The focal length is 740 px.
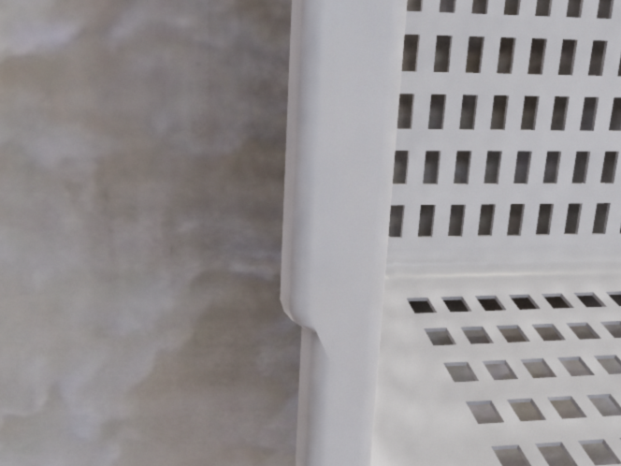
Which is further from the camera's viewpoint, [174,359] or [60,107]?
[174,359]

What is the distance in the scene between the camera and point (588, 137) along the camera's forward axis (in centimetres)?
22.6

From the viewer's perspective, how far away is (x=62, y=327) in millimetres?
209

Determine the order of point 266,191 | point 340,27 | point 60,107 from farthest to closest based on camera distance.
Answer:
point 266,191, point 60,107, point 340,27

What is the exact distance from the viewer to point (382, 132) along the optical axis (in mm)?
104

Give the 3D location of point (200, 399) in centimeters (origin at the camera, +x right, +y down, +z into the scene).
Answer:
(-3.4, 5.1, 22.6)

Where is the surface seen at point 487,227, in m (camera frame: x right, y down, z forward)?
(0.054, -0.002, 0.234)

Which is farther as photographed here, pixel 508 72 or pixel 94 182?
pixel 508 72

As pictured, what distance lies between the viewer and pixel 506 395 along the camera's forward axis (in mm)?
181

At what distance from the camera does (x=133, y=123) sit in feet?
0.65

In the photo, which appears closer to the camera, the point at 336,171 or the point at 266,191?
the point at 336,171

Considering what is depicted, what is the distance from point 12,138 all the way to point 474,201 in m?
0.13

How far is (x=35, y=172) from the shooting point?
0.20m

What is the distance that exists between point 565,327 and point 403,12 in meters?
0.13

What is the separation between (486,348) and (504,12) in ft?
0.31

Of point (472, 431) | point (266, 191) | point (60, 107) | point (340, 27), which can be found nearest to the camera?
point (340, 27)

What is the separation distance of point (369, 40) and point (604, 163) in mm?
161

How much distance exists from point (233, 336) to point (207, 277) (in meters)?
0.02

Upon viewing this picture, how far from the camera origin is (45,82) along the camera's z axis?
19.1 cm

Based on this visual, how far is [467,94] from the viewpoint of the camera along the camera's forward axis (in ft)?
0.72

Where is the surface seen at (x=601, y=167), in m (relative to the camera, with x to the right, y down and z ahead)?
(0.087, -0.019, 0.230)

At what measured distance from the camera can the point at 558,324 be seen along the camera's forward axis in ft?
0.69

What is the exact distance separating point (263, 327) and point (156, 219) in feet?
0.15
